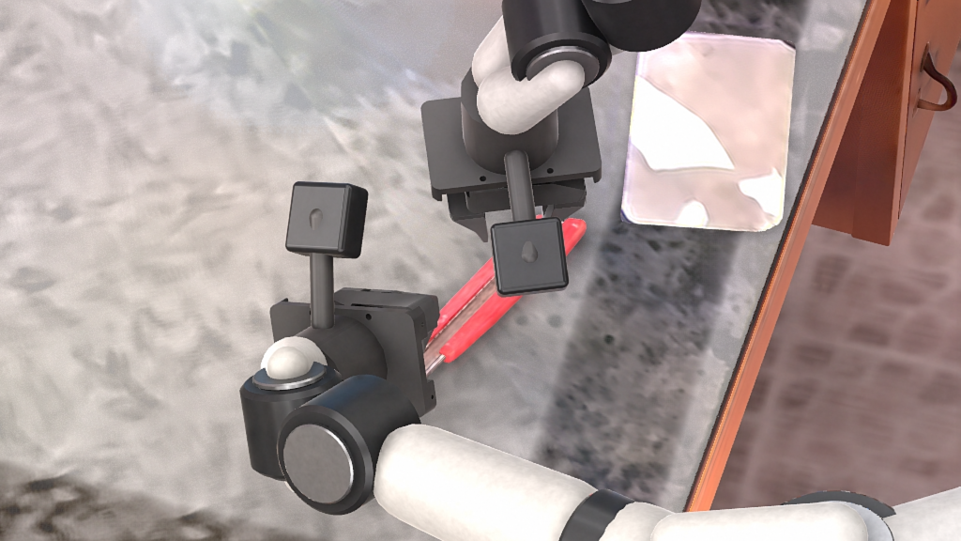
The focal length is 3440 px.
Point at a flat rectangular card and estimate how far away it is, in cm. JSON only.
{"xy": [713, 167], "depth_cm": 219.2}
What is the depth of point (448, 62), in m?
2.251
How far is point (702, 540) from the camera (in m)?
1.757
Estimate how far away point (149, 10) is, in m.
2.287
